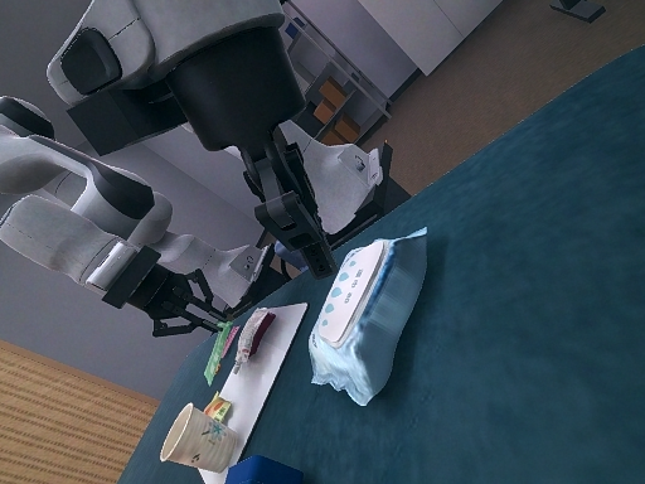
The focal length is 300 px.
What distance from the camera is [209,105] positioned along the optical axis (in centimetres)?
16.7

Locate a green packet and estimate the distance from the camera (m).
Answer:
(208,374), 0.526 m

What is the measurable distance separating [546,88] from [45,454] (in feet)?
9.27

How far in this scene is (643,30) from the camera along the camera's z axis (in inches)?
50.92

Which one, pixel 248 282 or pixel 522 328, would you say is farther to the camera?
pixel 248 282

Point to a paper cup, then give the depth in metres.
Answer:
(205, 434), 0.424 metres

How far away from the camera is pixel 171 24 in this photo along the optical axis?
14.3 cm

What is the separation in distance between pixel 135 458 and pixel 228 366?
52.5 centimetres

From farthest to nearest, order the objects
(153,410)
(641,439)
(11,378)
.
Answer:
(153,410) > (11,378) > (641,439)

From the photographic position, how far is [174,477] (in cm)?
57.7

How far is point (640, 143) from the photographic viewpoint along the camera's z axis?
9.00 inches

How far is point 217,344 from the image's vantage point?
542 millimetres

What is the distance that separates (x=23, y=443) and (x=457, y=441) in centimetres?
172.4

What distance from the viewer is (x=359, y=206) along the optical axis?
0.55 m

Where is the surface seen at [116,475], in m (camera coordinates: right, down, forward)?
(-0.881, 1.000, 1.303)

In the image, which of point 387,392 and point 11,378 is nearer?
point 387,392

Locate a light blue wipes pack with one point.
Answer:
(373,303)

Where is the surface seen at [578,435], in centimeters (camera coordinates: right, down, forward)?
(13.8, 10.4, 16.4)

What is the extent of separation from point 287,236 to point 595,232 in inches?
8.59

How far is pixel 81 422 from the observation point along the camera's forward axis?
1334 mm
